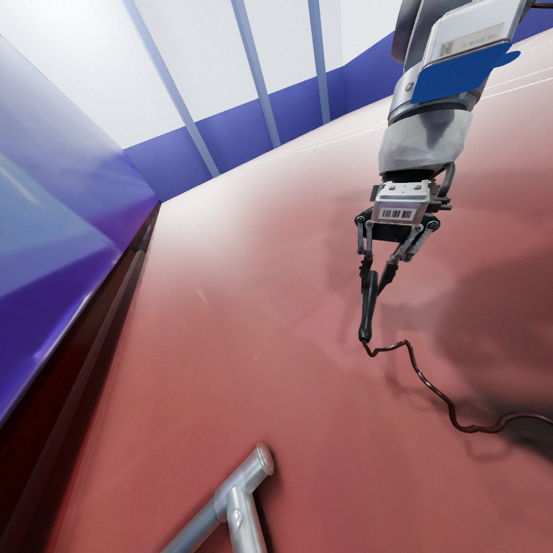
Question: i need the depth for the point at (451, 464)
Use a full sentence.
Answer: The distance between the camera and the point at (451, 464) comes out to 0.166 m.

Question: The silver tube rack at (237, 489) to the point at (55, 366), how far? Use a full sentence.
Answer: The distance separating the silver tube rack at (237, 489) and the point at (55, 366) is roughly 0.526 m.

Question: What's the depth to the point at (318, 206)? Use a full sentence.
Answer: Relative to the camera, the point at (318, 206) sits at a depth of 0.772 m.

